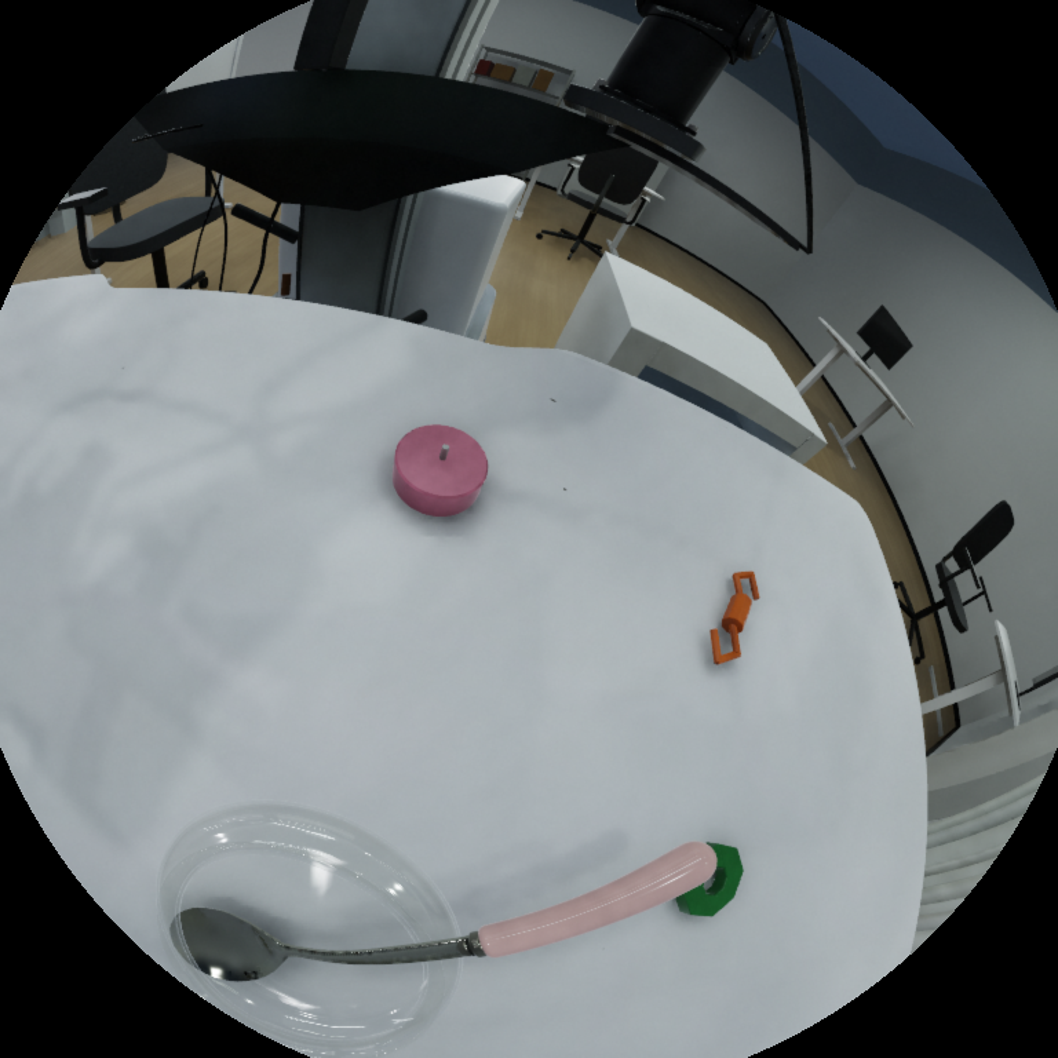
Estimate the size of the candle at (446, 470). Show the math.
Actual size ≈ 3.5 cm
Edges: (392, 470), (487, 470)
Apparent size = 487 - 392 = 95 px
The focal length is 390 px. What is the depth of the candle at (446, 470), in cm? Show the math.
Distance = focal length * actual size / apparent size = 390 * 3.5 / 95 = 14.4 cm
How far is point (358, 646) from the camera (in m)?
0.112
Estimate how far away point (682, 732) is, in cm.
13.6
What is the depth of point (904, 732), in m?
0.193
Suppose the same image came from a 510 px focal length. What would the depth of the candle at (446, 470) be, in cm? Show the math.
Distance = focal length * actual size / apparent size = 510 * 3.5 / 95 = 18.8 cm
